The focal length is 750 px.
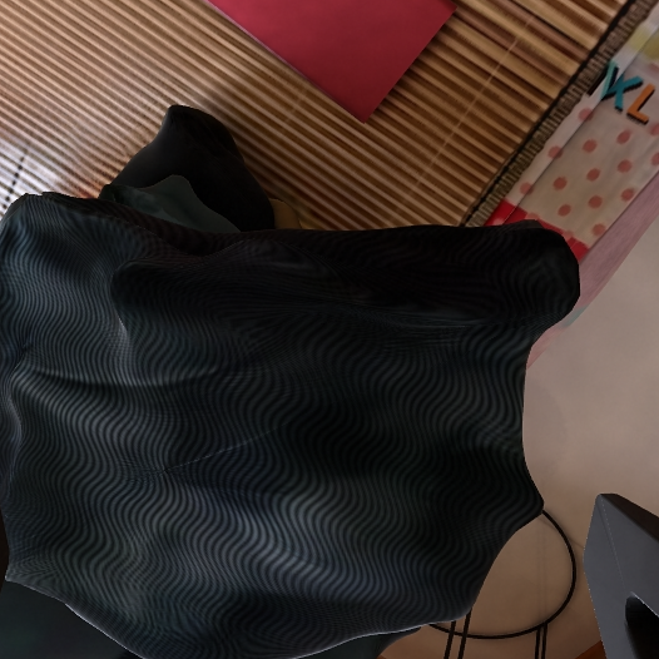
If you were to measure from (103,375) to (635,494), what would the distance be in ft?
3.263

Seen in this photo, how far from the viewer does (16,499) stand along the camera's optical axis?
0.360 m

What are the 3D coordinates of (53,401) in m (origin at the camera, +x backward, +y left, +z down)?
(-0.352, 0.131, 0.034)

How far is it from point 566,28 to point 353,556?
11.38 inches

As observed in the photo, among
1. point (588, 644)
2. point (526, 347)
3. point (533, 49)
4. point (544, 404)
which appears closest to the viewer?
point (526, 347)

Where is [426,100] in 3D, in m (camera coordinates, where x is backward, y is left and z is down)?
(-0.427, -0.056, -0.131)

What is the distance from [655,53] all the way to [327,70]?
17.6 centimetres

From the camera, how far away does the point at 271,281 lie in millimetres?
294

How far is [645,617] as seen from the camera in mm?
104

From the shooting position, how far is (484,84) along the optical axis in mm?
416

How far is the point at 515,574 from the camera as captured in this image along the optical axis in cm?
126.3

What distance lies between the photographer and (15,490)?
1.178 ft

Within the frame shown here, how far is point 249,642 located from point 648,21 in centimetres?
37.1

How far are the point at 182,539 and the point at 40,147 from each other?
1.063 ft

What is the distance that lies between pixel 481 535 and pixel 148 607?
0.525ft

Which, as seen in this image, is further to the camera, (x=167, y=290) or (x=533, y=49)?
(x=533, y=49)

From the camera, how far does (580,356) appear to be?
1.056m

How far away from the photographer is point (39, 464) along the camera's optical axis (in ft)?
1.157

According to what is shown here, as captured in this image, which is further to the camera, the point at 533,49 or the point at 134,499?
the point at 533,49

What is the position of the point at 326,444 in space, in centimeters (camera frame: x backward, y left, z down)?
(-32.0, 0.1, 4.9)

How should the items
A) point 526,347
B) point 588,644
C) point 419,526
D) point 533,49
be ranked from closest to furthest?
1. point 526,347
2. point 419,526
3. point 533,49
4. point 588,644

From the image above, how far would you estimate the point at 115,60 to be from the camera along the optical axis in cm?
47.1

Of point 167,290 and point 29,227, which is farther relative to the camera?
point 29,227
